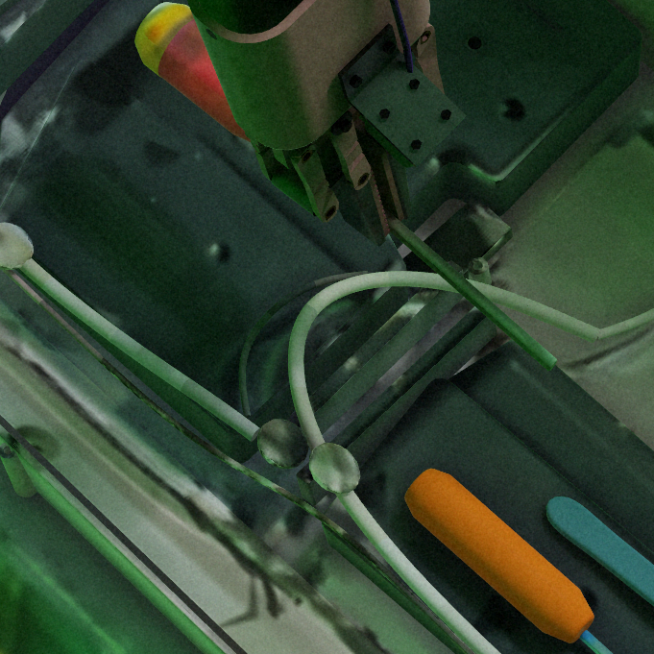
Tell me how far into the scene the orange screwdriver at pixel (x=556, y=605) sits, measured from the camera. I need it in meters.
1.35 m

Along the viewing direction, how far away is the spot at pixel (x=311, y=115)? I need it in meters.
1.21 m

Straight-line distance, the orange screwdriver at pixel (x=556, y=605) to the spot at pixel (x=609, y=27)? I need it in meters.
0.27 m

how far is the spot at pixel (x=202, y=641) from the spot at pixel (x=311, y=115) in real life
I need it in meters.
0.27 m

please estimate depth for the spot at pixel (x=609, y=27)
I need it in meters.
1.47 m

